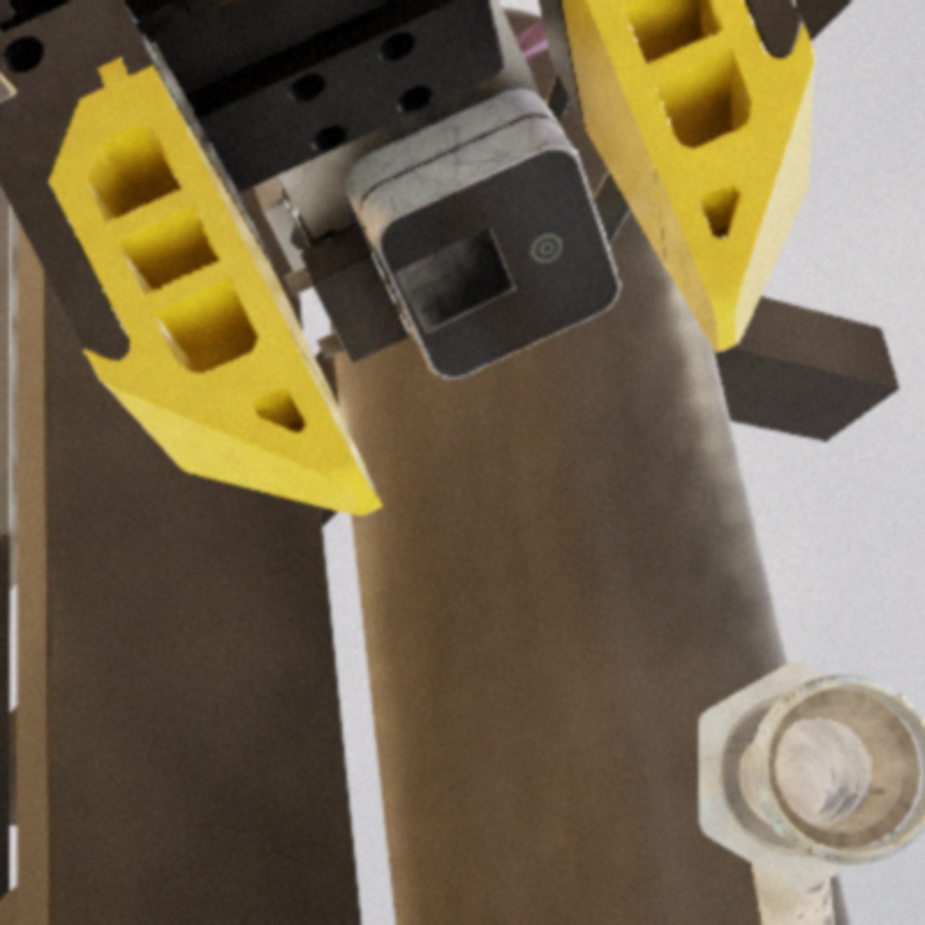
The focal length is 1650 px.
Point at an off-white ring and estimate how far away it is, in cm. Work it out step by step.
Location: (900, 840)
Opposite edges: (847, 675), (847, 864)
Size in pixels = 864 − 675 = 189 px
Physical size ≈ 1.7 cm
Depth = focal length × physical size / size in pixels = 1650 × 1.7 / 189 = 14.8 cm
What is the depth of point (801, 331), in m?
0.876
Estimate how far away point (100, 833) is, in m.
1.063
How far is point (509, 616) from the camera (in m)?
0.642
